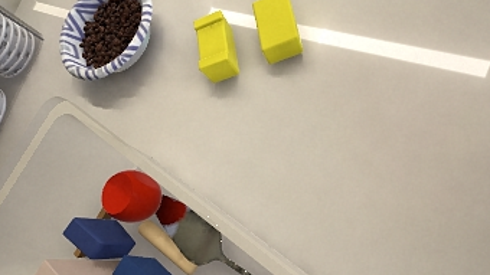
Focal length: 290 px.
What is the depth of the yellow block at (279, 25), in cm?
29.7
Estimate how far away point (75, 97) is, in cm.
41.4
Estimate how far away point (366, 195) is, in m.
0.257
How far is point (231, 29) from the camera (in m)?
0.342
